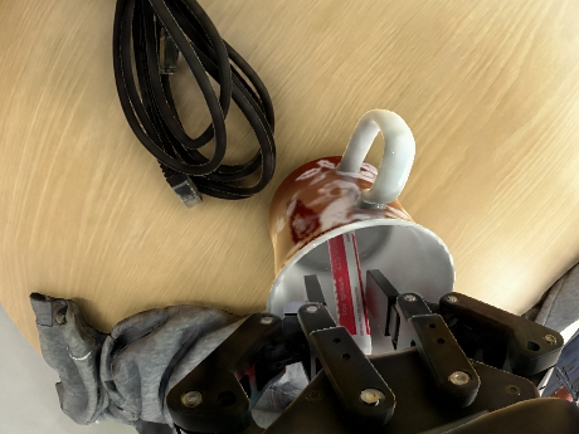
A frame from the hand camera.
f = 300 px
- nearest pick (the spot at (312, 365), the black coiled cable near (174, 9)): the spot at (312, 365)
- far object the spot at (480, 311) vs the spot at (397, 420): the spot at (480, 311)
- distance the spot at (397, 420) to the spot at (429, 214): 18.5 cm
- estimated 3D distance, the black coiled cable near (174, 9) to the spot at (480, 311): 19.4 cm
